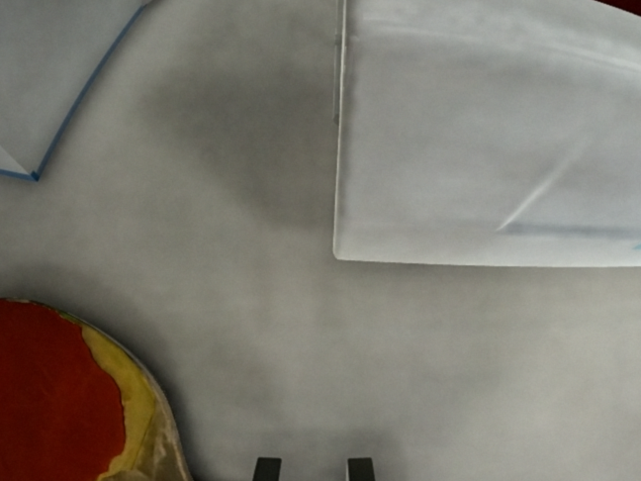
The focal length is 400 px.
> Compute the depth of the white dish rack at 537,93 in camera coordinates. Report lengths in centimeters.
About 5.1 cm.
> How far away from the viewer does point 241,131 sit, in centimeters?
About 19.5 cm.
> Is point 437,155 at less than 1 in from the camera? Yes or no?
No.
